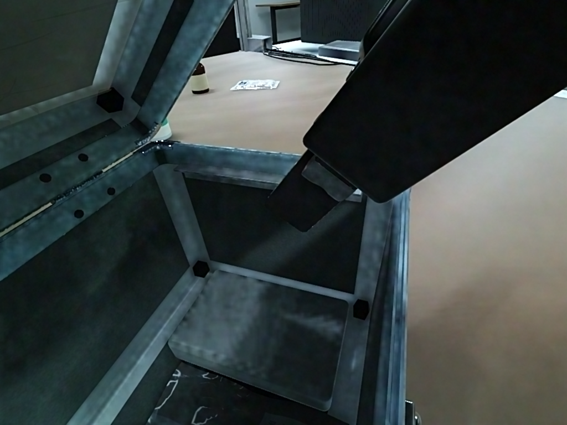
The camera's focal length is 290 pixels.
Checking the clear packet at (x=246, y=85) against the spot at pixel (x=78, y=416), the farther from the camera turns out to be the clear packet at (x=246, y=85).
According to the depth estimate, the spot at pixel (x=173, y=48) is 14 cm from the camera.
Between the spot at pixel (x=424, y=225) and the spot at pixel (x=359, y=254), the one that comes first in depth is the spot at pixel (x=359, y=254).
